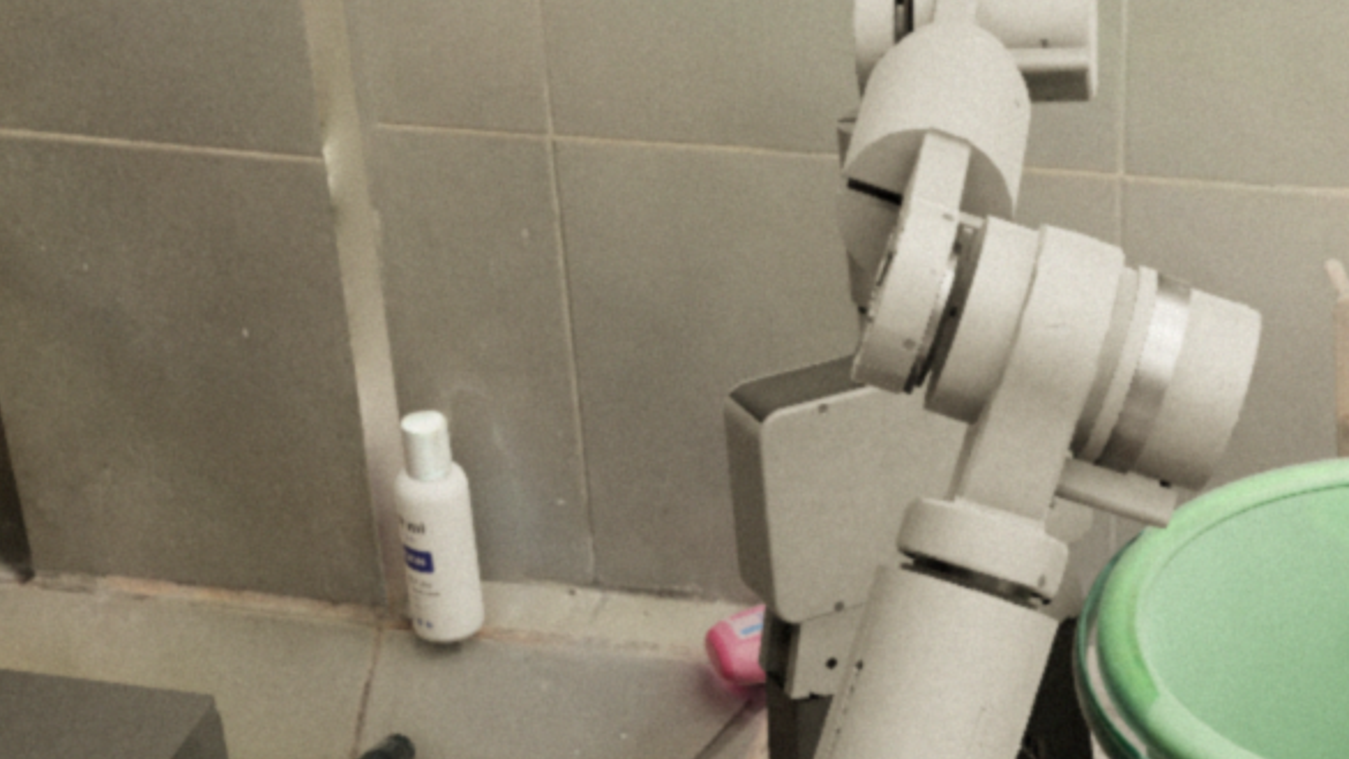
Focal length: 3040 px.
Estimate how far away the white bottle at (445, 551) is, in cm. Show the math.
Physical size: about 4.5 cm
Opposite edges: (403, 557), (474, 548)
Size in the image = sqrt((474 - 403)^2 + (557 - 548)^2) = 72 px
Depth = focal length * physical size / size in the image = 3040 * 4.5 / 72 = 190.0 cm
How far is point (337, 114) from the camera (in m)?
1.818
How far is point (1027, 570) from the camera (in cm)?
113.8
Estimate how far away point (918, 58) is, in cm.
127.5
